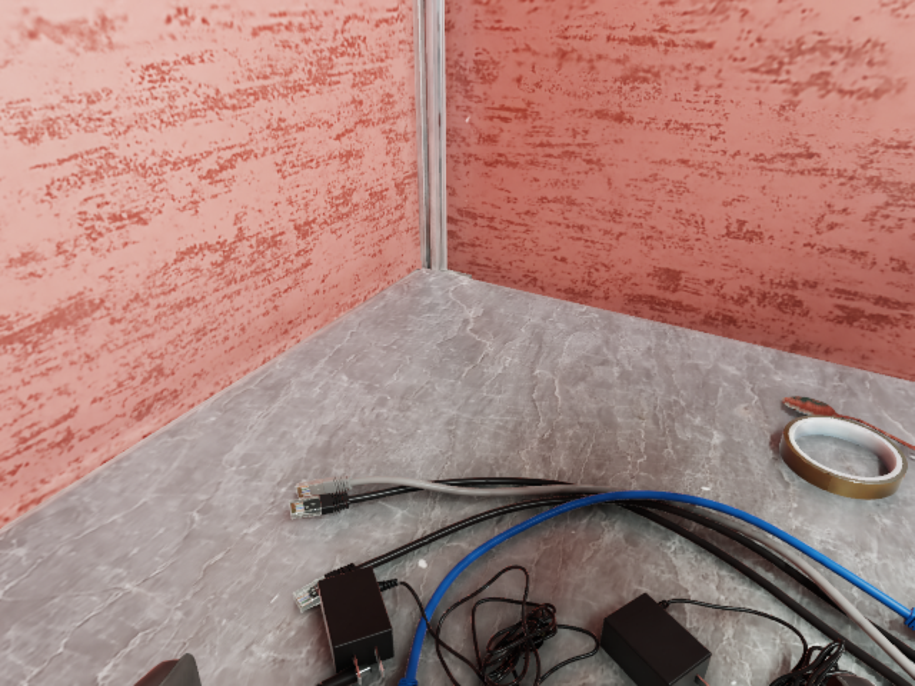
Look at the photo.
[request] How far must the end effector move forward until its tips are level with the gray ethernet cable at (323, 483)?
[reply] The forward distance from the fingertips along the tool axis to the gray ethernet cable at (323, 483) is 0.324m.
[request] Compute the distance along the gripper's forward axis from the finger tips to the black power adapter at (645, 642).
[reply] The along-axis distance from the fingertips to the black power adapter at (645, 642) works out to 0.195m.
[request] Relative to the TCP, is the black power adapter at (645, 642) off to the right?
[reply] Yes.
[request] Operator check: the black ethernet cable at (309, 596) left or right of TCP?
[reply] Aligning the TCP with the black ethernet cable at (309, 596) requires a shift to the left.
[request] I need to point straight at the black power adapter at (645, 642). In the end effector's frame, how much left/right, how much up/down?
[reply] Aligning the claw with the black power adapter at (645, 642) in the end effector's frame takes 0.088m right and 0.214m down.
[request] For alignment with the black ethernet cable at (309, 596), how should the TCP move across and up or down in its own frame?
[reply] To center the black ethernet cable at (309, 596) on the tool axis, the gripper moves 0.113m left and 0.225m down.
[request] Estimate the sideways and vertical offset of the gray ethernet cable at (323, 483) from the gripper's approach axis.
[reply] The in-plane displacement from the gripper axis to the gray ethernet cable at (323, 483) amounts to 0.126m left and 0.211m down.
